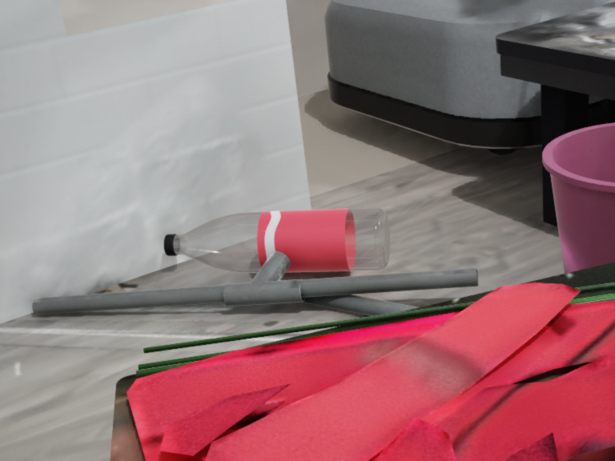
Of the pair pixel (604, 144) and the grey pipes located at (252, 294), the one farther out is the grey pipes located at (252, 294).
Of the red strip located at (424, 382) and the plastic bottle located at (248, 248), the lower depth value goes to the red strip.
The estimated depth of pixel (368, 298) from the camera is 1.18 m.
